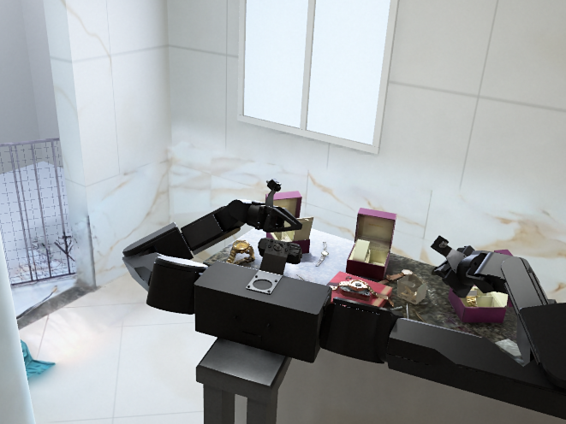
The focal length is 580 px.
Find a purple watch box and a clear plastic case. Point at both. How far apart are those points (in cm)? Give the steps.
Purple watch box: pixel (371, 220), depth ≈ 176.7 cm
Clear plastic case: pixel (410, 284), depth ≈ 163.5 cm
Difference in the image plane ≈ 19.6 cm
Depth difference = 176.7 - 163.5 = 13.2 cm
Total distance = √(difference in the image plane² + depth difference²) = √(19.6² + 13.2²) = 23.6 cm
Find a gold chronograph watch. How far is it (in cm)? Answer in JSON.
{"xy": [241, 247], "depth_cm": 172.6}
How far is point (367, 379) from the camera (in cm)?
173.1
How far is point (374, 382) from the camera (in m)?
1.719
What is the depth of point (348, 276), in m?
1.661
